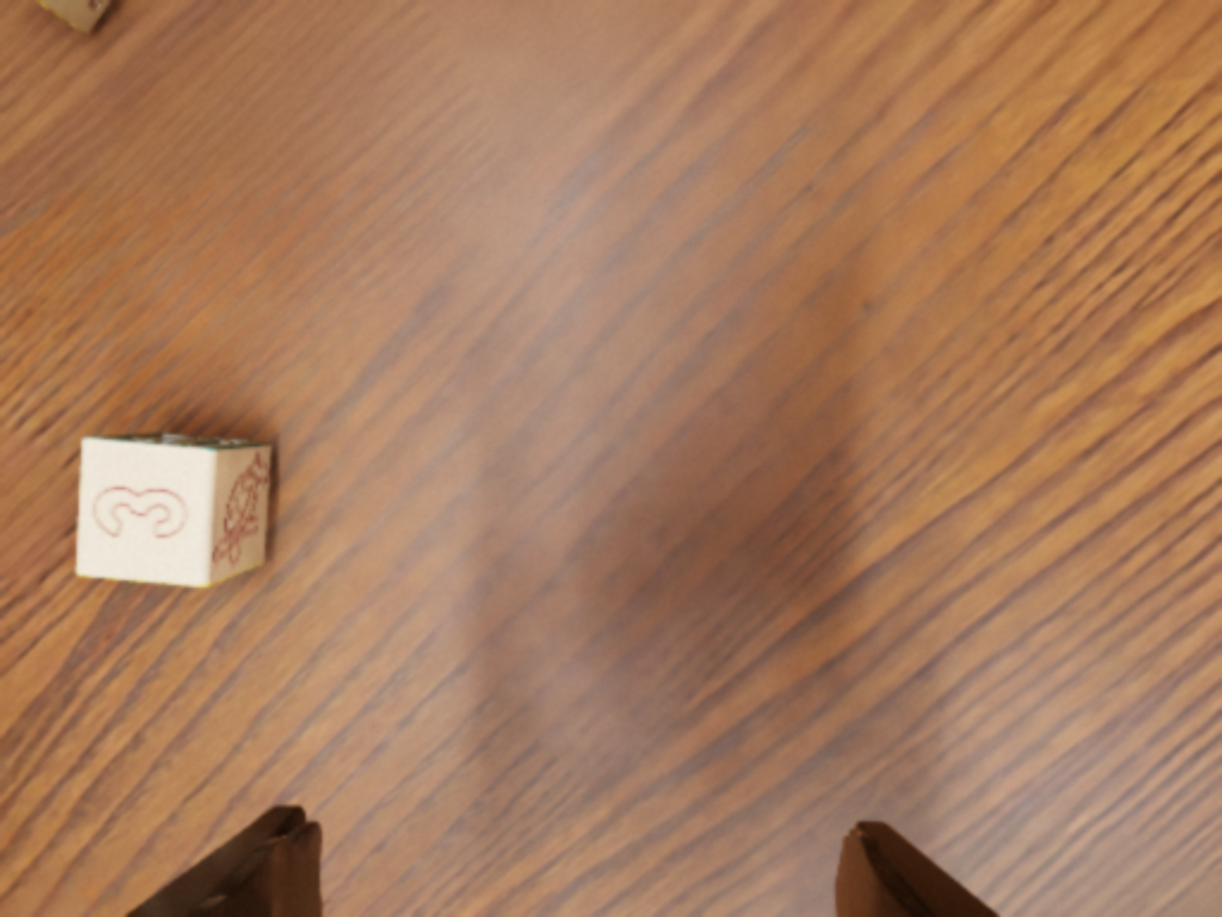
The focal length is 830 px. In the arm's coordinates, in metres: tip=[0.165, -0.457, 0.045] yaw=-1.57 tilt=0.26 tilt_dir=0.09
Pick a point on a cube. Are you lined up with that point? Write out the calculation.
Cube: at (170, 533)
Where the gripper would land: (609, 613)
Gap right in the picture ≈ -0.093 m
Gap up in the picture ≈ 0.022 m
Picture right, in the arm's axes = (cos(yaw), sin(yaw)) = (cos(-1.57), sin(-1.57)) = (0.001, -1.000)
Picture up, in the arm's axes = (-sin(yaw), cos(yaw)) = (1.000, 0.001)
Move = gap right × picture right + gap up × picture up = -0.093 × (0.001, -1.000) + 0.022 × (1.000, 0.001) = (0.022, 0.093) m
New position = tip + move = (0.165, -0.457) + (0.022, 0.093) = (0.187, -0.364) m
Distance to move = √(0.022² + 0.093²) = 0.096 m
Lined up (within 0.02 m)? 0.096 ≥ 0.02, so no
